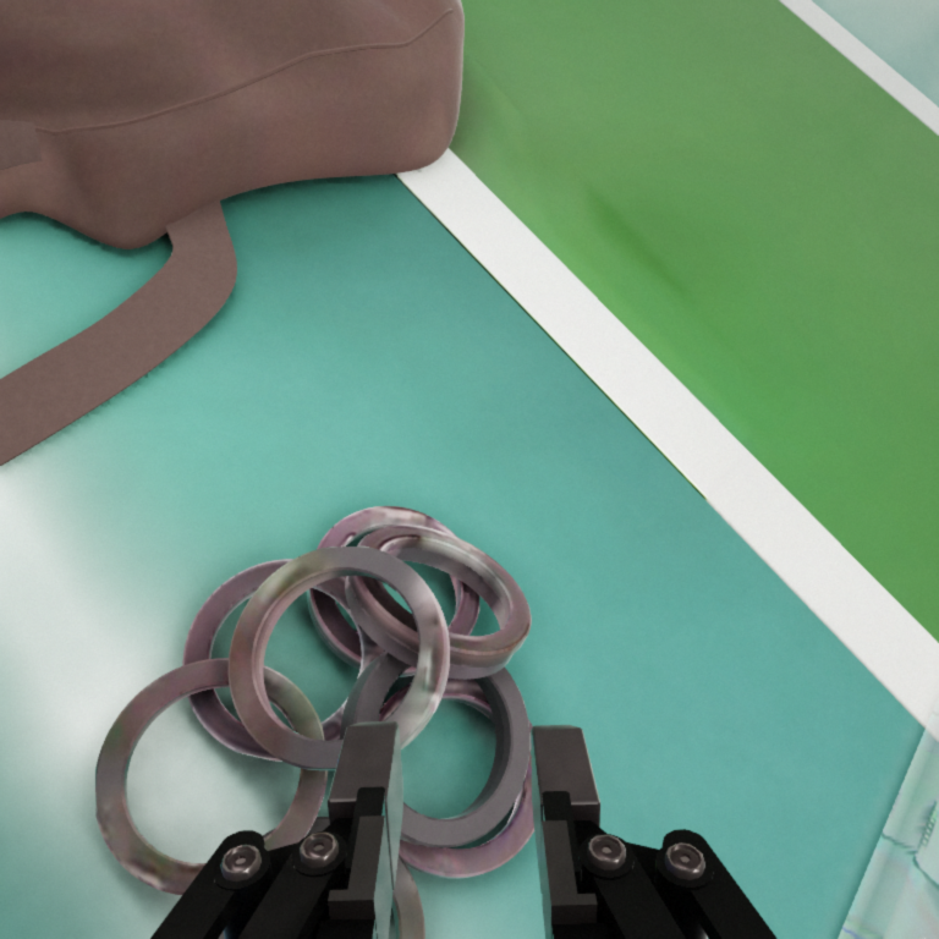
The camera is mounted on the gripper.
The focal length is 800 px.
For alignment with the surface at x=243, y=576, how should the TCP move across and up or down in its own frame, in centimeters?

Left by 6.5 cm, down by 1.8 cm.

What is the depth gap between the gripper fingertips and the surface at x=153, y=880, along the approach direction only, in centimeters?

3.2 cm.

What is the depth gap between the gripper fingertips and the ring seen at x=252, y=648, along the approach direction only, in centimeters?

6.5 cm.

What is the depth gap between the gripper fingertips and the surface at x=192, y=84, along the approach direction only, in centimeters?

21.9 cm.

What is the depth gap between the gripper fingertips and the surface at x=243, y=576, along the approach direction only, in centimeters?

9.8 cm.

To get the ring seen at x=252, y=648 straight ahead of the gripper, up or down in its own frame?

Down.

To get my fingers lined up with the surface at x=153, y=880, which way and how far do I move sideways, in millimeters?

Left by 74 mm.

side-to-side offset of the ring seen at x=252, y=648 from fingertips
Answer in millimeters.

Left by 55 mm.

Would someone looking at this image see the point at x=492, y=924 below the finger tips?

Yes.

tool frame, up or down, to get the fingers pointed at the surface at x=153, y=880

Down.

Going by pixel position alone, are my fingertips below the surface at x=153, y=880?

No.

